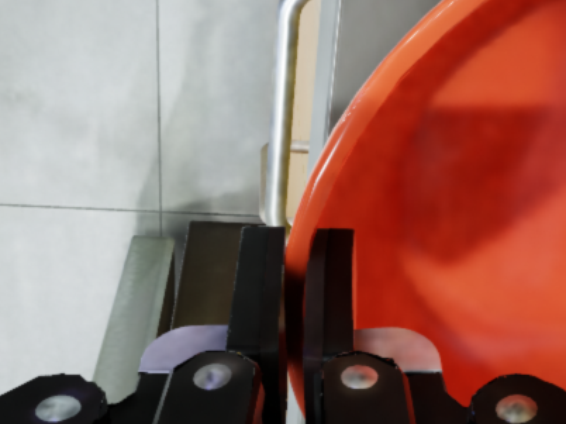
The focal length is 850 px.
- Is the drawer handle at pixel column 286, row 72 leftward or rightward of the gripper?
- left
- how far ahead along the gripper direction is the drawer handle at pixel column 286, row 72
- 6 inches
